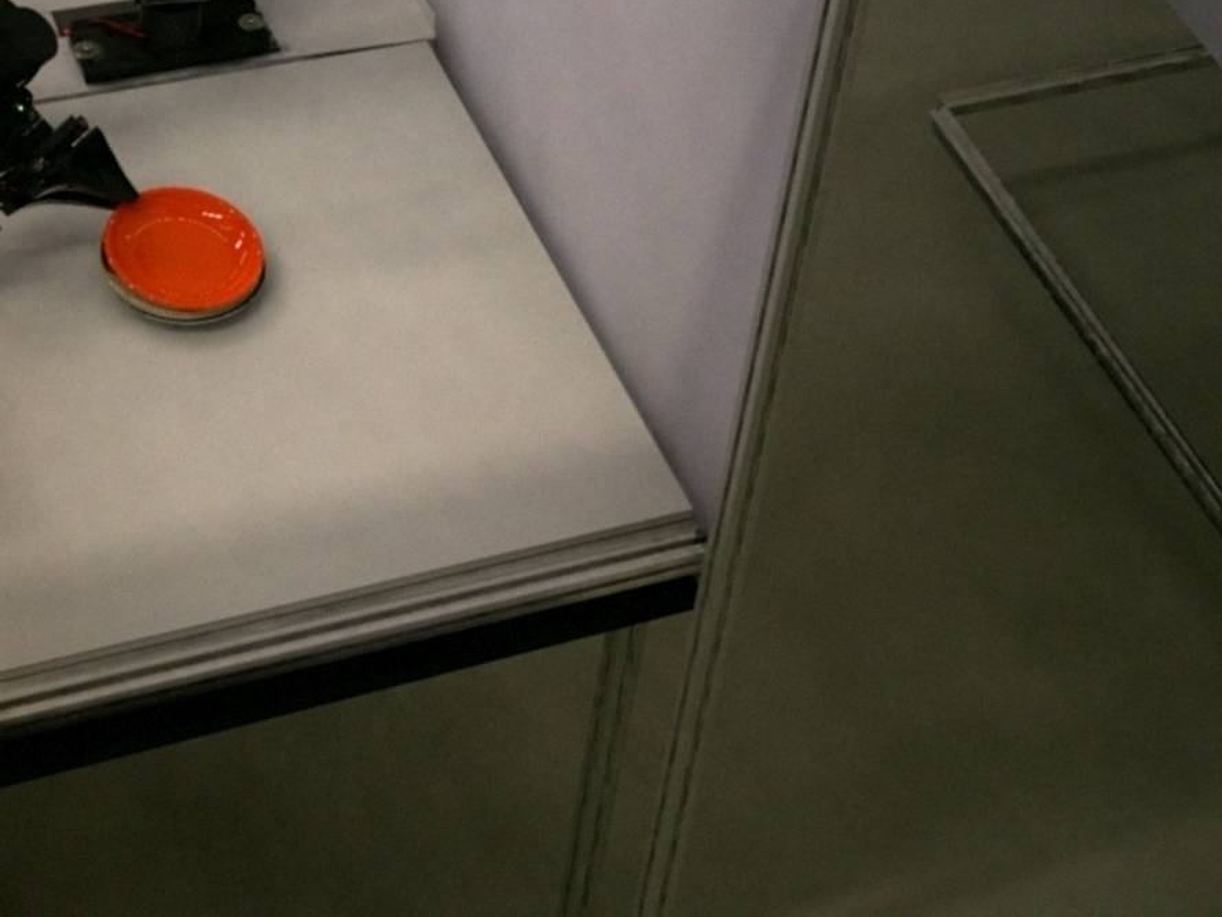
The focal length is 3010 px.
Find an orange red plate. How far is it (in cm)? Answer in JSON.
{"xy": [176, 252], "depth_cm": 288.5}
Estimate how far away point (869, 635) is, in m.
3.715
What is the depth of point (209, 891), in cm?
332.5
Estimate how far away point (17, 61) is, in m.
2.743
